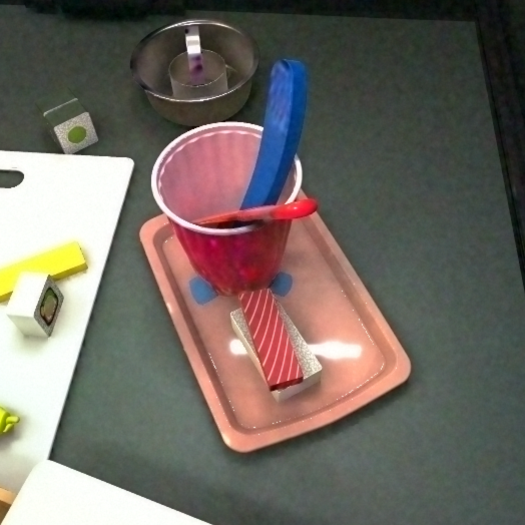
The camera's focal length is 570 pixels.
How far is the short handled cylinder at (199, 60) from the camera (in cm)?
55.9
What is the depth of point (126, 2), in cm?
63.5
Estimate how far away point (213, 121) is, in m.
0.548
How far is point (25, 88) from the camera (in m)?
0.601
